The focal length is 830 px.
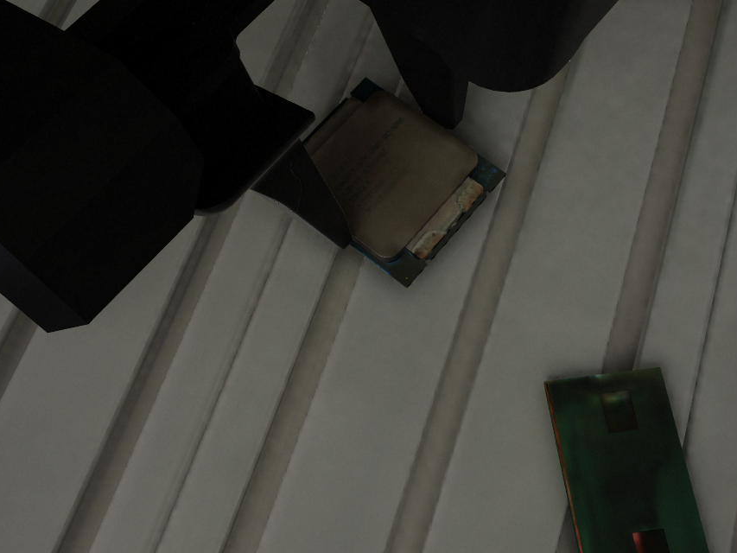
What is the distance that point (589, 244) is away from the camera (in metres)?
0.24

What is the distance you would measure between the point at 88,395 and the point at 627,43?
0.19m

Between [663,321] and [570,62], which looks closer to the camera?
[663,321]

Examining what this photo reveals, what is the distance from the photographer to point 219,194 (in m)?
0.15

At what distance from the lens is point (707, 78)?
0.26 metres

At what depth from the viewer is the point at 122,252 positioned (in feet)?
0.45

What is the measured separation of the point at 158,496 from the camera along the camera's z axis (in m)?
0.21

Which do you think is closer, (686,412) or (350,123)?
(686,412)

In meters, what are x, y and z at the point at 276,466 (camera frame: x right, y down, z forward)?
(-0.025, 0.051, 0.224)

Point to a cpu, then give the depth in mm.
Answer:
[404,207], 232 mm

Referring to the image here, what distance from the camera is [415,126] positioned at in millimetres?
242

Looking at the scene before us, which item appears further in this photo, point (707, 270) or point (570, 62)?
point (570, 62)

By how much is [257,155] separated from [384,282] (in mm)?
85

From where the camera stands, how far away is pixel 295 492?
21.3 centimetres

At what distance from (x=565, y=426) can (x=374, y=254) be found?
0.07 meters

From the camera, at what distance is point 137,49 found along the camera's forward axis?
0.502 feet

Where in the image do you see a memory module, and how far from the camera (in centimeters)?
(644, 506), 20.9 centimeters

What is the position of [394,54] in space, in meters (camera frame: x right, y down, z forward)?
(0.007, -0.062, 0.232)
